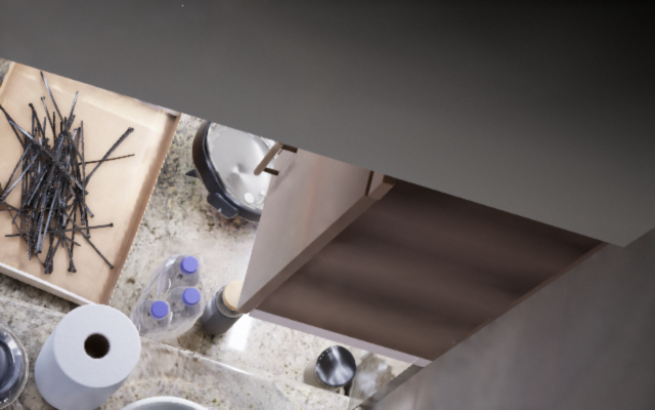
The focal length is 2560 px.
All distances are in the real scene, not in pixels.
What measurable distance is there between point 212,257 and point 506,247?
141.5 cm

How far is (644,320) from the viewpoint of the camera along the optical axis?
118.38 inches

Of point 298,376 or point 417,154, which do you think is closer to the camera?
point 417,154

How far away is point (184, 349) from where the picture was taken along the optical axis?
179.76 inches

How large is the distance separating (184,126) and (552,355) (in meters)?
1.544

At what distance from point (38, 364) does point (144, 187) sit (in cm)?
46.8

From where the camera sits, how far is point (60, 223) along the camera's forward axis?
467.3 centimetres

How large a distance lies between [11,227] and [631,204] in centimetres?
188.6

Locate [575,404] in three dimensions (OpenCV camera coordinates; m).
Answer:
(0.309, 0.248, 3.192)

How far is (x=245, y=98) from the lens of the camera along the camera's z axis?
299.3cm

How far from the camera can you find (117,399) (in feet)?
14.795

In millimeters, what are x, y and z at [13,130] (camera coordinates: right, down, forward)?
(-575, -136, 4695)

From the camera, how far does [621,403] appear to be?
299.7 cm

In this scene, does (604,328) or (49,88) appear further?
(49,88)

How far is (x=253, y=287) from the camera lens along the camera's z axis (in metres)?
3.984

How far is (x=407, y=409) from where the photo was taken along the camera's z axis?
4177mm
